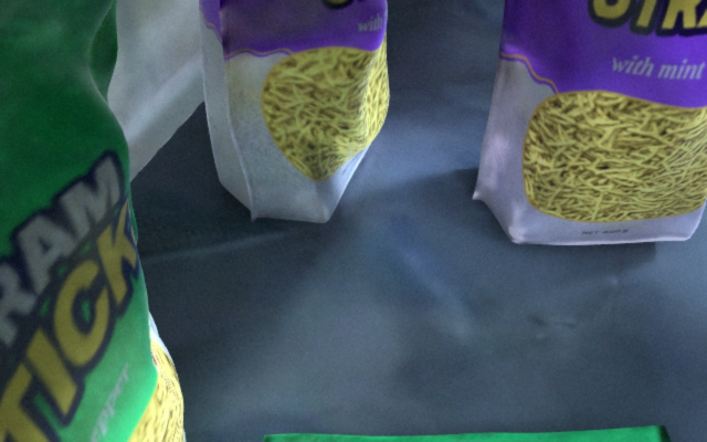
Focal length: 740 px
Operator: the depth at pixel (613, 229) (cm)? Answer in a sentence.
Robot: The distance from the camera to pixel (613, 229) comes out to 43.6 cm.
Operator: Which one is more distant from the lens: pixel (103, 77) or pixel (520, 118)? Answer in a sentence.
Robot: Of pixel (103, 77) and pixel (520, 118), the more distant from the viewpoint is pixel (520, 118).
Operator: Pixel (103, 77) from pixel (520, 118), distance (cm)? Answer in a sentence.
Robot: The Euclidean distance from pixel (103, 77) to pixel (520, 118) measures 23.9 cm.
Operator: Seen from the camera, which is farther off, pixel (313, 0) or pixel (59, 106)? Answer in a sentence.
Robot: Depth comparison of pixel (313, 0) and pixel (59, 106): the farther is pixel (313, 0).
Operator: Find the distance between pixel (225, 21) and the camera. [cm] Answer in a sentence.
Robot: From the lens, pixel (225, 21) is about 34.3 cm away.
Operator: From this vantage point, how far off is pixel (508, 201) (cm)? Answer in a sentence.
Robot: Pixel (508, 201) lies at roughly 44.3 cm from the camera.
